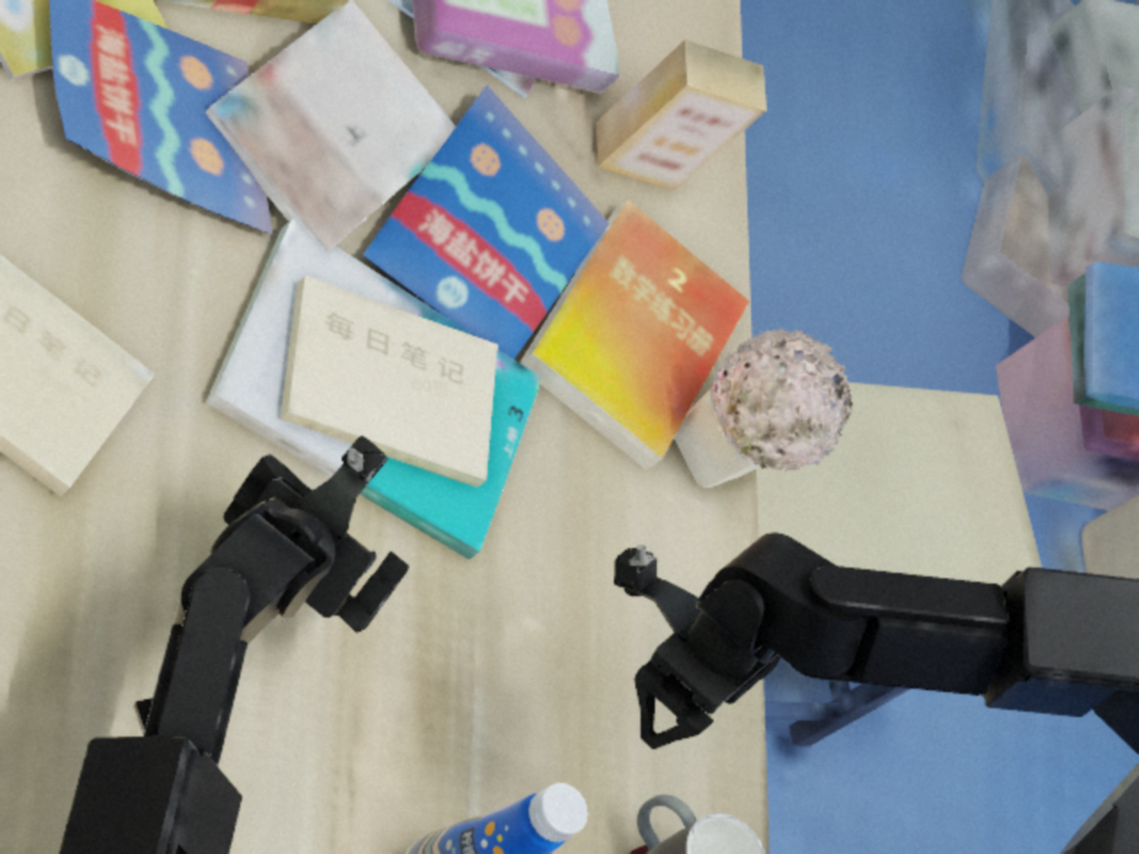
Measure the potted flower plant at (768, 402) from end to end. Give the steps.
Actual size: about 15.8 cm
Opposite edges: (685, 419), (848, 386)
Size in pixels = sqrt((848 - 685)^2 + (419 - 386)^2) = 166 px
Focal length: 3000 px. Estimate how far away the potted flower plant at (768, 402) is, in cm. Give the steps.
Depth = focal length * actual size / size in pixels = 3000 * 15.8 / 166 = 285.5 cm
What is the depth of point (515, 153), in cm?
278.0
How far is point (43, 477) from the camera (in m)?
2.393
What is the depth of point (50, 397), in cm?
241.3
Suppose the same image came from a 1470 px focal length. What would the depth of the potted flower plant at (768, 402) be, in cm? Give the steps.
Depth = focal length * actual size / size in pixels = 1470 * 15.8 / 166 = 139.9 cm
